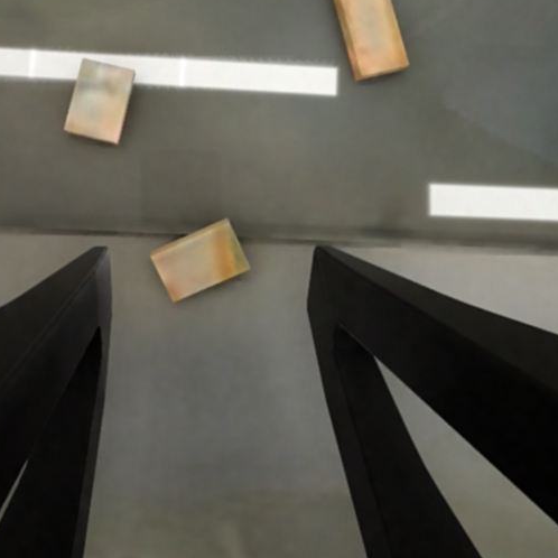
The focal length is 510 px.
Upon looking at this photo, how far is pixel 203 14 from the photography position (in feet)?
0.366

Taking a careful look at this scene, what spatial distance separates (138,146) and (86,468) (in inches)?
2.67

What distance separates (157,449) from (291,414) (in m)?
0.032

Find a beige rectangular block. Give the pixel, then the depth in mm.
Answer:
(198, 266), 117 mm

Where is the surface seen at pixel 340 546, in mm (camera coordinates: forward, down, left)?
(137, 57, -11)

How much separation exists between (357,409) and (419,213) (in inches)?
2.32

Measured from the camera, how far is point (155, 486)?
0.126 metres

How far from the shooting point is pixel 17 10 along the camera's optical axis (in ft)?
0.333

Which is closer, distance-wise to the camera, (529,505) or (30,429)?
(30,429)

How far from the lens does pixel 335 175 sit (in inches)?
4.84

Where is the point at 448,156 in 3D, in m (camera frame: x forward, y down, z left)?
(0.128, -0.030, -0.038)

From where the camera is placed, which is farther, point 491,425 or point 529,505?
point 529,505

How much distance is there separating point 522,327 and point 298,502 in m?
0.089

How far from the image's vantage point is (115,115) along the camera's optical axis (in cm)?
10.6

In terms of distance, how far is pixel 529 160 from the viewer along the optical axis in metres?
0.132

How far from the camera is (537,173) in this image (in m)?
0.133

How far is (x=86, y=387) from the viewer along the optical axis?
0.078 metres
